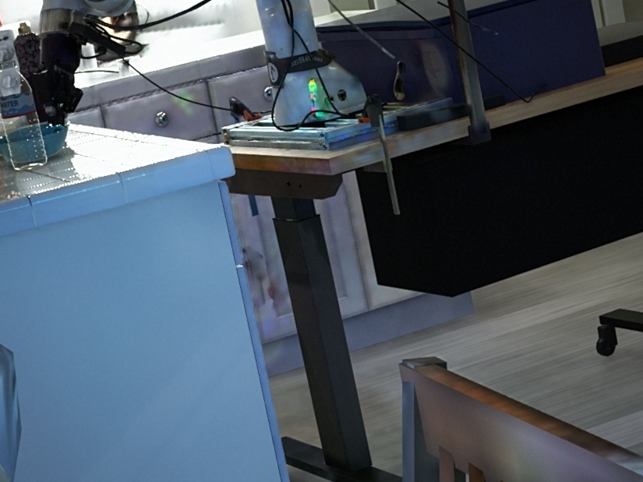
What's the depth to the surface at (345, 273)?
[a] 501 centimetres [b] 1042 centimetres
a

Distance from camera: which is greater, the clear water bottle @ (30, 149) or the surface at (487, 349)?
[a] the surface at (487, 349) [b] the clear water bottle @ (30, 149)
a

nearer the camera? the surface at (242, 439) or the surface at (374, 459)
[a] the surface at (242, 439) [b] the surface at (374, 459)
a

